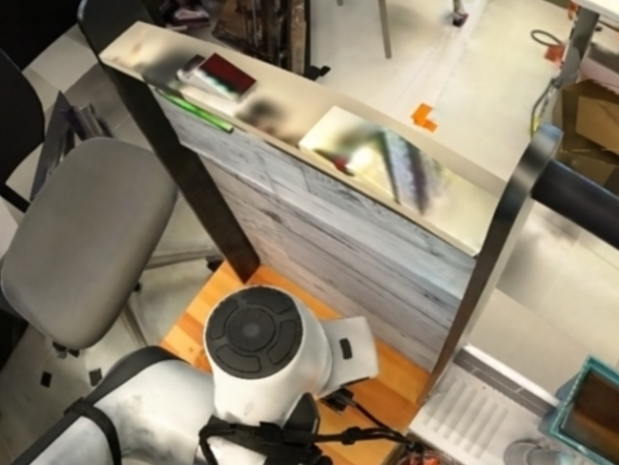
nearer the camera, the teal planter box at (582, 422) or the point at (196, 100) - the point at (196, 100)
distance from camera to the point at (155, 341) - 133.3cm
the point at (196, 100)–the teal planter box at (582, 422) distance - 51.3cm
